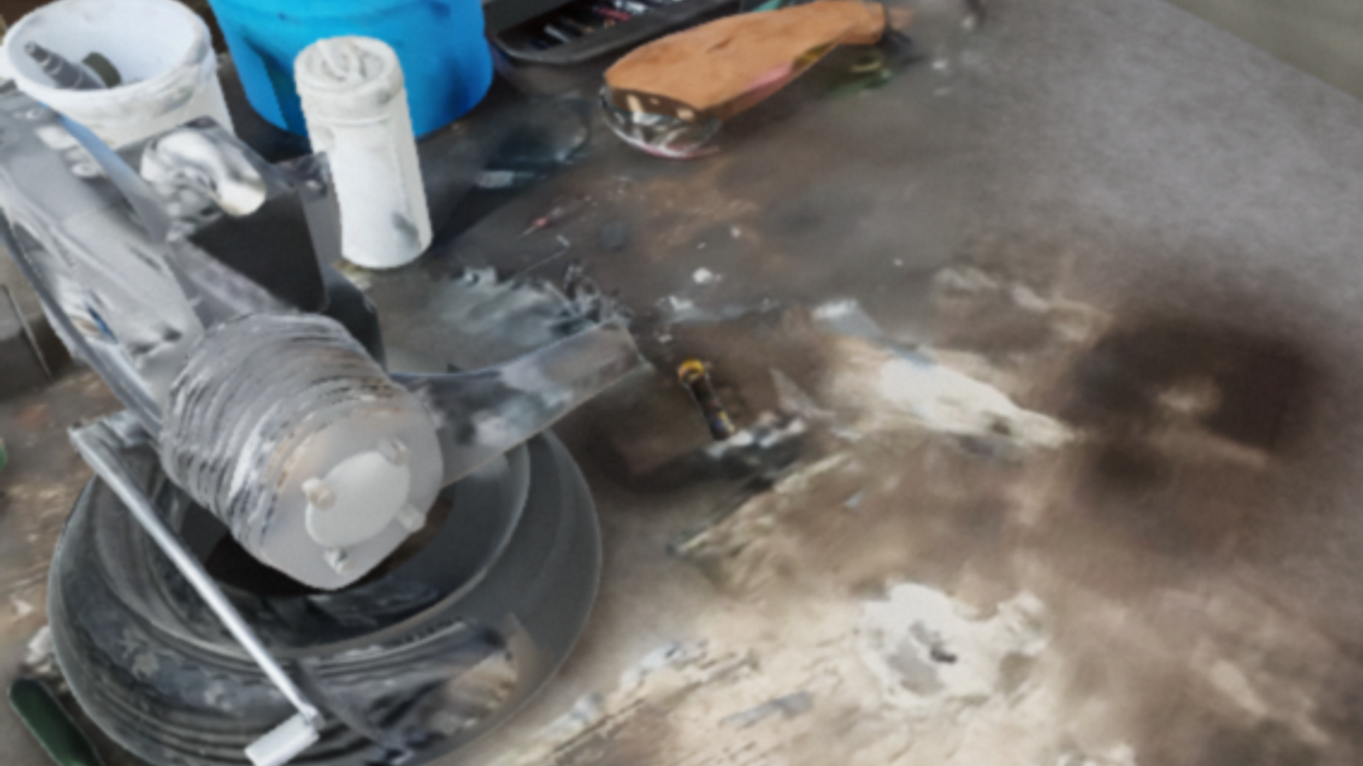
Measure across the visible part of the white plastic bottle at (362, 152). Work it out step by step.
Actual size: about 22.1 cm
Edges: (342, 36), (383, 267)
Apparent size = sqrt((383 - 342)^2 + (267 - 36)^2) = 235 px
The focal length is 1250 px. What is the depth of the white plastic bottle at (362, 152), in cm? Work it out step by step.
Depth = focal length * actual size / apparent size = 1250 * 22.1 / 235 = 117.6 cm
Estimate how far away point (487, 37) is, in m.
1.469
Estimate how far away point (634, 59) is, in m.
1.432
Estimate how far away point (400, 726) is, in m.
0.861
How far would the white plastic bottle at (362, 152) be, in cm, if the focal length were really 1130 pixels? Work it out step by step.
Depth = focal length * actual size / apparent size = 1130 * 22.1 / 235 = 106.3 cm
